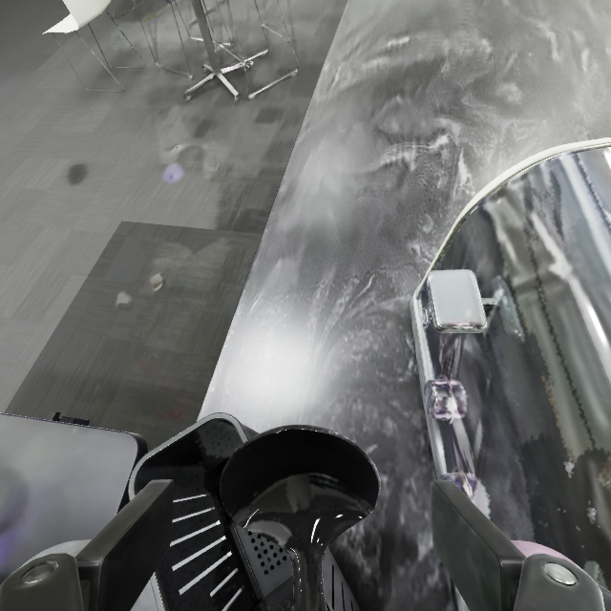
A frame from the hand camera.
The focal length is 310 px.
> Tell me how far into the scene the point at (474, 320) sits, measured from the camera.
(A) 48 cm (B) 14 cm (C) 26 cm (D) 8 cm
B
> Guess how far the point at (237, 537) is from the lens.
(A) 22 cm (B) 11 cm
A
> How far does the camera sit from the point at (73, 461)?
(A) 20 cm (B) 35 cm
B
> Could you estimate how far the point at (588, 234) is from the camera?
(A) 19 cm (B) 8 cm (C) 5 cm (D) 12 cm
D
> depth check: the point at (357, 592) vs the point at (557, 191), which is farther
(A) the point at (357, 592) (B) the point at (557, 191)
A
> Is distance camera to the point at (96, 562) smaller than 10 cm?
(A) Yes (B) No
A
